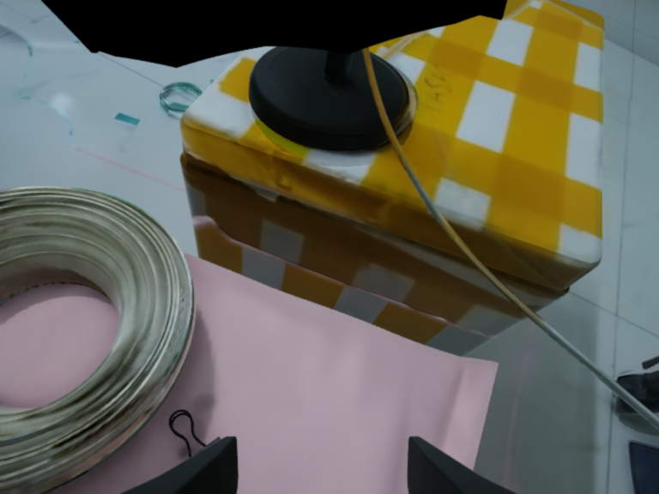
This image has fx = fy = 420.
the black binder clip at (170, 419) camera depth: 20.0 cm.
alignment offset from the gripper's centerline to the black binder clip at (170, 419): 7.4 cm left; 4.1 cm down.
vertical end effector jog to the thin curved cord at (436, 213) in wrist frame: 5.9 cm up.
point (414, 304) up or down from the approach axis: Down.
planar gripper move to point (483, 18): 15.4 cm right; 22.9 cm up.
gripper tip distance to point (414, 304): 25.3 cm.
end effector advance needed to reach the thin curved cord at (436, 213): 7.9 cm.
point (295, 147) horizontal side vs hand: Left.
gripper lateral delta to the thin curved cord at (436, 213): 4.8 cm right.
